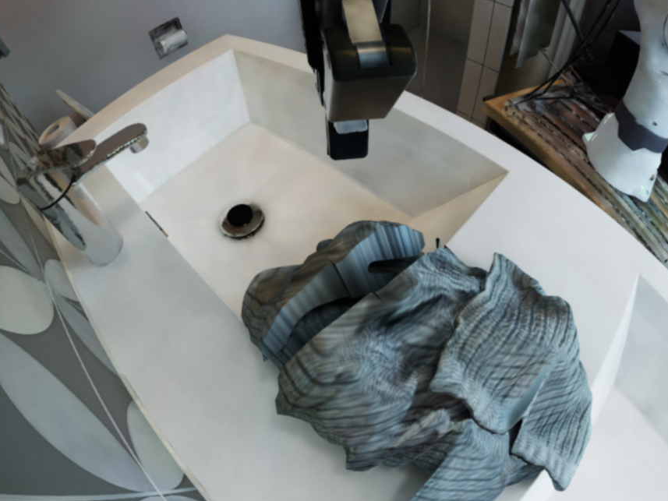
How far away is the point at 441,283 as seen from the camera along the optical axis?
0.644 ft

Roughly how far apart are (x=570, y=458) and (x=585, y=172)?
1.897ft

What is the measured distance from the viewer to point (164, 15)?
1193 mm

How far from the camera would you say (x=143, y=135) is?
1.006 ft

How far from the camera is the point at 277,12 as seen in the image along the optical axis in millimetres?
1606

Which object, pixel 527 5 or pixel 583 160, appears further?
pixel 527 5

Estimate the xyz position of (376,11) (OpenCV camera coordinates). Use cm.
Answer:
(1.6, -8.5, 10.7)

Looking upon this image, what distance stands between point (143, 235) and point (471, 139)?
409 mm

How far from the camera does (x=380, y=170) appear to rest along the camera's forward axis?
0.510 metres

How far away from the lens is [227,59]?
613mm

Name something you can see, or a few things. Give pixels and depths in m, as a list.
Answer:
- faucet handle (40, 185): 0.235 m
- tap (68, 219): 0.276 m
- gray towel (406, 354): 0.195 m

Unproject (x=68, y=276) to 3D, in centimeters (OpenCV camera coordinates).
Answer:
(-31.5, 2.2, 33.9)

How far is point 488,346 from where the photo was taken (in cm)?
18.8

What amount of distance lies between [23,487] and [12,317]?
0.135 meters

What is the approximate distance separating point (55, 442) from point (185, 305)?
198 millimetres

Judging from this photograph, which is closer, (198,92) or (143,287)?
(143,287)

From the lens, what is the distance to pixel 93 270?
0.344 metres

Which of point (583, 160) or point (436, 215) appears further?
point (583, 160)
